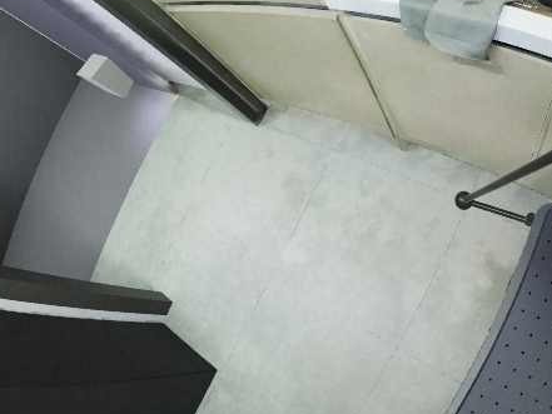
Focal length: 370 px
Input: What is the depth value of the grey cloth at pixel (473, 30) (feet)?
Output: 1.8
Input: closest to cam between pixel (470, 145) and pixel (309, 178)?
Output: pixel (470, 145)
Input: Estimate how far from the lens pixel (183, 328) is. I need it in feet.
Output: 5.5
Input: Please report the distance between the lens and pixel (265, 41). I need it in feet.
Output: 3.5
Input: Checking: how far is pixel (233, 339) from my camera right now (feet)?
Output: 5.1
Input: Could you estimate how far pixel (342, 255) is from the camera (feet)?
Output: 4.7
Input: Would you say pixel (352, 193) sits under 7 feet away from the camera? Write 1 for yes and 0 for no.
Output: 1
